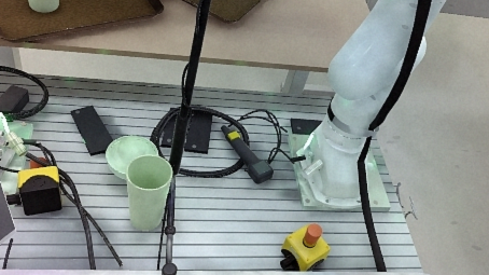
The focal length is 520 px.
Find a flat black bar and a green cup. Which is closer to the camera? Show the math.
Flat black bar: at (97, 137), depth: about 122.0 cm
Green cup: at (142, 183), depth: about 108.1 cm
Compare the depths: 108.1 < 122.0
Answer: green cup
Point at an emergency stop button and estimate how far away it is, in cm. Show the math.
Pixel: (30, 195)
Endpoints: (29, 169), (37, 214)
Apparent size = sqrt((37 - 29)^2 + (214 - 169)^2) = 46 px
Real size: about 9.5 cm
Distance from the camera = focal length * real size / apparent size = 520 * 9.5 / 46 = 107.4 cm
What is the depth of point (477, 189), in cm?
244.2
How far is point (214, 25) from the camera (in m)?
1.366
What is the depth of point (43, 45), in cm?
118.7
